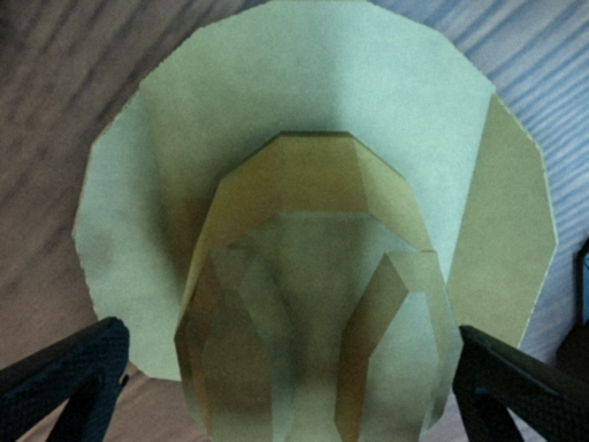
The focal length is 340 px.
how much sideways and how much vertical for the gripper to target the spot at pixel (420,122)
4.1 cm to the right and 5.1 cm up to line up with the spot at pixel (420,122).
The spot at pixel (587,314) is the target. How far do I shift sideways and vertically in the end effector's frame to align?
In gripper coordinates, pointing the fingers straight at the spot at pixel (587,314) calls for a shift of 11.6 cm to the right and 2.0 cm down.
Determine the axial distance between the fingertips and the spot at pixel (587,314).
Something like 2.9 cm.
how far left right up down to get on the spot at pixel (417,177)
That's 4.3 cm to the right and 3.4 cm up.
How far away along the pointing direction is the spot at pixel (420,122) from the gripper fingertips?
It's 3.2 cm.
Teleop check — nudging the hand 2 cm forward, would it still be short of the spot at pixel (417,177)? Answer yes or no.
yes
